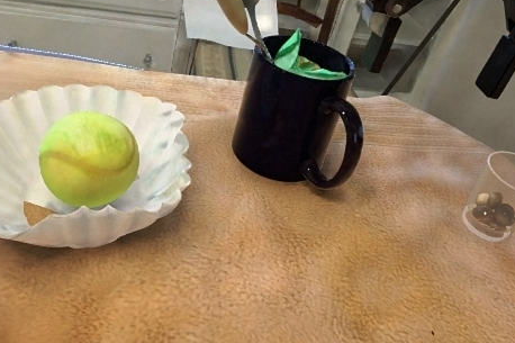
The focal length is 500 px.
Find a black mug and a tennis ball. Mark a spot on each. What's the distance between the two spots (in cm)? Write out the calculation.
Black mug: at (268, 122), depth ≈ 38.5 cm
Tennis ball: at (84, 153), depth ≈ 30.0 cm
Gap in the image plane ≈ 11.8 cm
Depth gap = 38.5 - 30.0 = 8.5 cm
Distance = √(gap in the image plane² + depth gap²) = √(11.8² + 8.5²) = 14.5 cm
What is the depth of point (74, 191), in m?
0.303
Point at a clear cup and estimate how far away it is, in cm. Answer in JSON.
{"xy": [508, 174], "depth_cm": 39.8}
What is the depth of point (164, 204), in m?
0.294
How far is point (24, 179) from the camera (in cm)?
34.4
